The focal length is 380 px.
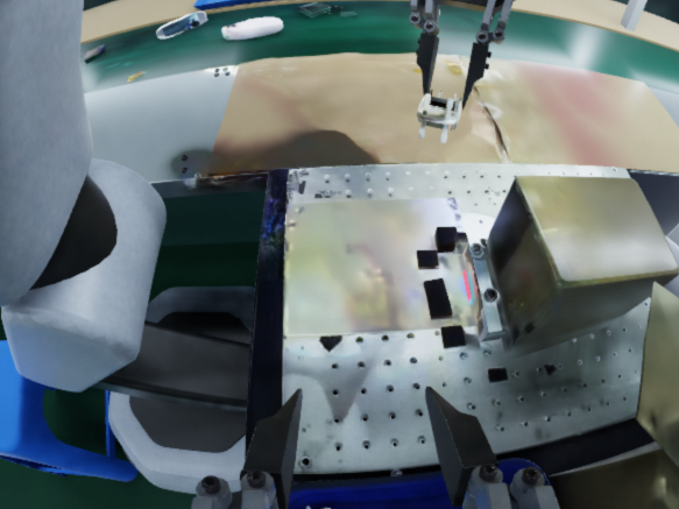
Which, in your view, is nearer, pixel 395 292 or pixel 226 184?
pixel 395 292

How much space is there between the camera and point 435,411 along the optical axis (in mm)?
142

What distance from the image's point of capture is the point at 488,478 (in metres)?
0.092

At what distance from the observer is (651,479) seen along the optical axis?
16.0 centimetres

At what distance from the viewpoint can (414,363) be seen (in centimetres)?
33.8

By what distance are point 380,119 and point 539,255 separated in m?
0.373

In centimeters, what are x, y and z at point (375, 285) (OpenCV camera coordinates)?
(3.6, 3.1, 37.9)

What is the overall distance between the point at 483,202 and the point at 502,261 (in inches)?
4.83

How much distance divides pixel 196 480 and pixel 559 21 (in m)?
1.445

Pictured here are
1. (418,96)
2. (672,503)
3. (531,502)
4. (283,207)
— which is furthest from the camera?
(418,96)

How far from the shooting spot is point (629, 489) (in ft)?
0.577

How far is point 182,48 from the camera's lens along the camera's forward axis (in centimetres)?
72.7

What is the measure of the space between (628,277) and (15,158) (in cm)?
40.5

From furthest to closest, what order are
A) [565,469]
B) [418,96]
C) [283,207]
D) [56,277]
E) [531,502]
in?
[418,96] → [283,207] → [565,469] → [56,277] → [531,502]

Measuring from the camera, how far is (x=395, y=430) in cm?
30.8

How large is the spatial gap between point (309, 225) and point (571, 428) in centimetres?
34.6

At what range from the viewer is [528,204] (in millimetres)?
266

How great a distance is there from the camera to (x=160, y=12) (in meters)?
0.849

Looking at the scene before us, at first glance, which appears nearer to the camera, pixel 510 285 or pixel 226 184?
pixel 510 285

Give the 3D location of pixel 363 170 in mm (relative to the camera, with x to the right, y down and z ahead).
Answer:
(30, -102, 457)

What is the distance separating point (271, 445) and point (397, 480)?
0.215 m

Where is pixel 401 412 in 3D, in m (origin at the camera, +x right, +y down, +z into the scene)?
(0.054, 0.140, 0.315)

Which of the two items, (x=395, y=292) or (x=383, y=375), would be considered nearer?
(x=383, y=375)
